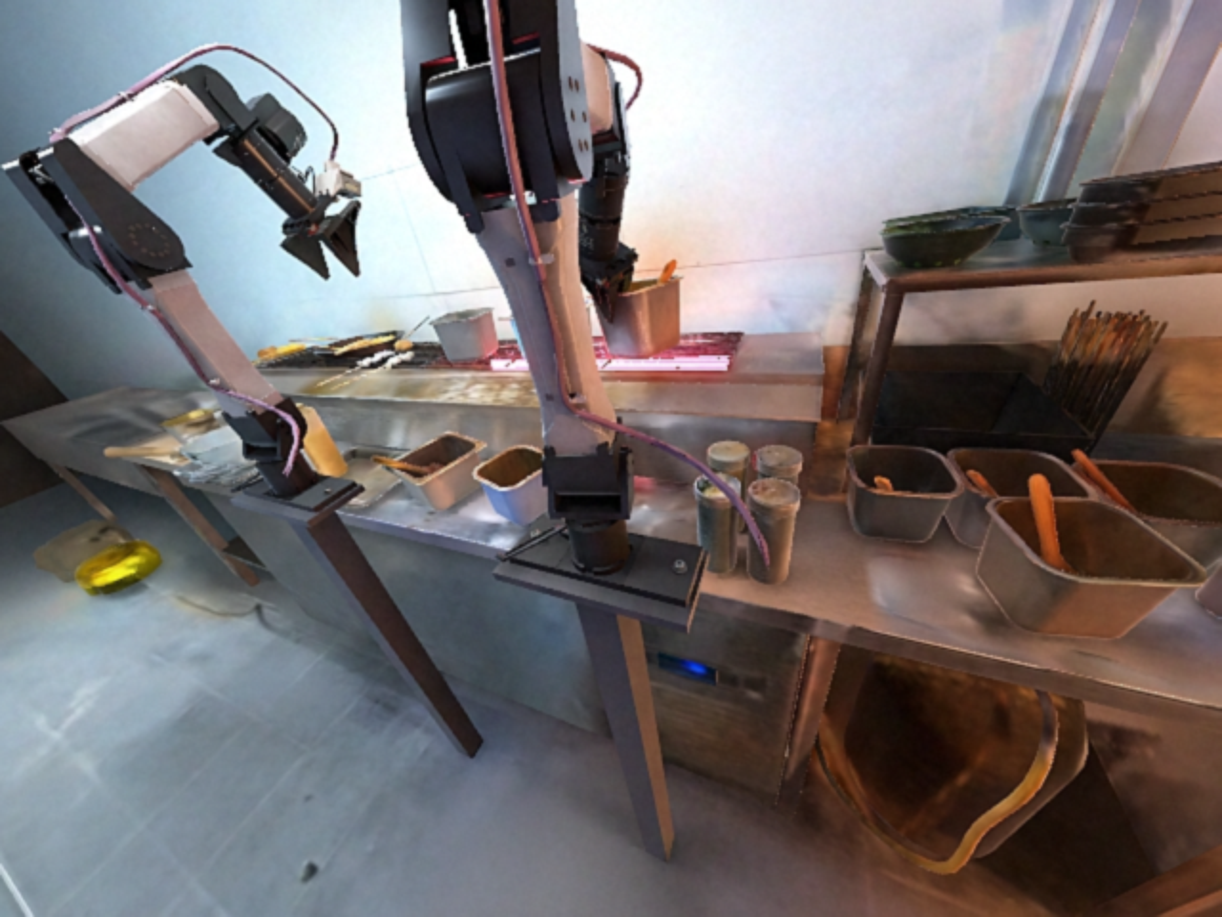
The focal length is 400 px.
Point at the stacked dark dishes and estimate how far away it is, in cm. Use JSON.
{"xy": [1161, 213], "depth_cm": 41.6}
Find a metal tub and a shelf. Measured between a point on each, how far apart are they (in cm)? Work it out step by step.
Metal tub: pixel (650, 306), depth: about 59.3 cm
Shelf: pixel (1032, 266), depth: about 49.4 cm
Offset in the image plane: about 46.8 cm
Depth offset = 59.3 - 49.4 = 9.9 cm
Straight-line distance = sqrt(offset in the image plane^2 + depth offset^2) = sqrt(46.8^2 + 9.9^2) = 47.8 cm
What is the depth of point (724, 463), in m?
0.59
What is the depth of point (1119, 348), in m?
0.60
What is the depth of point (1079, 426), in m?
0.58
